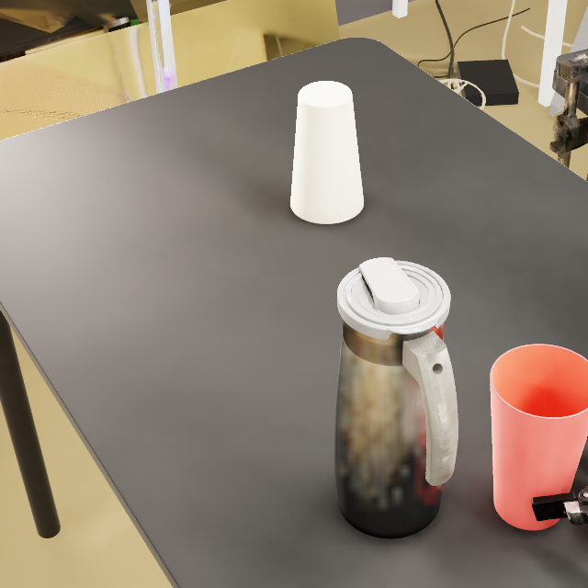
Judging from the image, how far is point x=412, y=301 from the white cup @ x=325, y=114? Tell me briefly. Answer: Point x=412, y=301 and the white cup @ x=325, y=114 are 1.5 feet apart.
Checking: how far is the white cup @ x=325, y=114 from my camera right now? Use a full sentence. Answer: From the viewpoint of this photo, the white cup @ x=325, y=114 is 4.2 feet away.
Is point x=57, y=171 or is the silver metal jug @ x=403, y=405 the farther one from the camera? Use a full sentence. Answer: Seen from the camera, of point x=57, y=171 and the silver metal jug @ x=403, y=405 the further one is point x=57, y=171.
